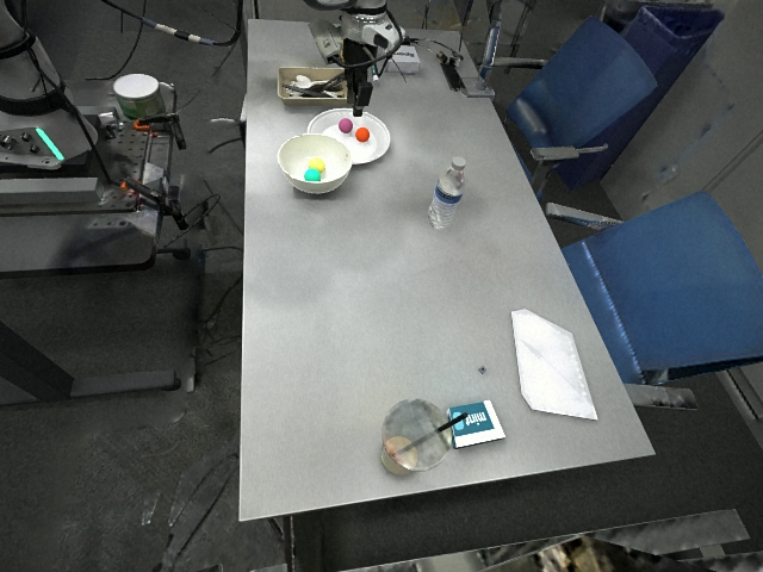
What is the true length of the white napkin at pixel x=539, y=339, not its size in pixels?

approximately 22.1 centimeters

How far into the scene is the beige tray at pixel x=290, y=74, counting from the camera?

approximately 127.3 centimeters

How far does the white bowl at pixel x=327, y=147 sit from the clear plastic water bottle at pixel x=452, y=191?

approximately 35.9 centimeters

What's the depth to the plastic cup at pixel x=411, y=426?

approximately 60.7 centimeters

